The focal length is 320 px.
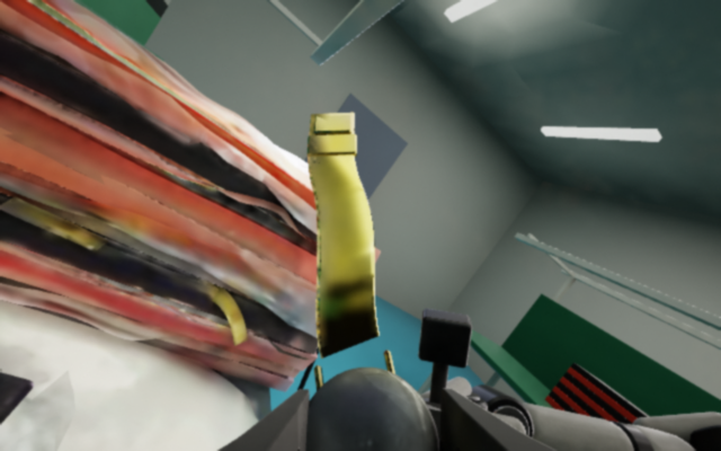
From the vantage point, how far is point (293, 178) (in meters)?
0.398

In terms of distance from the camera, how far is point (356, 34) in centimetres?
103.1

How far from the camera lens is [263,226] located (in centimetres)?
40.2

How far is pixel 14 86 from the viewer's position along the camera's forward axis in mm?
273

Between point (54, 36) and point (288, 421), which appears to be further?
point (54, 36)

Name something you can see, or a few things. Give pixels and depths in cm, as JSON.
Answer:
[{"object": "flat rectangular slab", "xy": [282, 297], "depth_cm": 42.3}, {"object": "yellow strap", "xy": [236, 317], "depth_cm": 40.7}]

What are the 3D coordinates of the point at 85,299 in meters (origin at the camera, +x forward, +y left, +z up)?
(0.352, 0.302, -0.081)

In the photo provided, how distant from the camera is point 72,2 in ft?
0.996

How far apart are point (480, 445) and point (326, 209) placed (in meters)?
0.074

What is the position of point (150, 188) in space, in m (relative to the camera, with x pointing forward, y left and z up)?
(0.339, 0.222, 0.039)

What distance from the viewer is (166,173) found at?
1.245 ft

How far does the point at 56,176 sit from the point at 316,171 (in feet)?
1.109

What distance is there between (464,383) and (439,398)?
3.22 inches

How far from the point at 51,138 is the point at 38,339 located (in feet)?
0.671

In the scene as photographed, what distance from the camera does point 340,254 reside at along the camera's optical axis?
0.099 m

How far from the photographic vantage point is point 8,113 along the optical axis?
27.8cm

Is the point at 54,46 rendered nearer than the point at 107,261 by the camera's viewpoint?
Yes

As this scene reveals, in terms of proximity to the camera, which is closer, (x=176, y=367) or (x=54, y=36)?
(x=54, y=36)
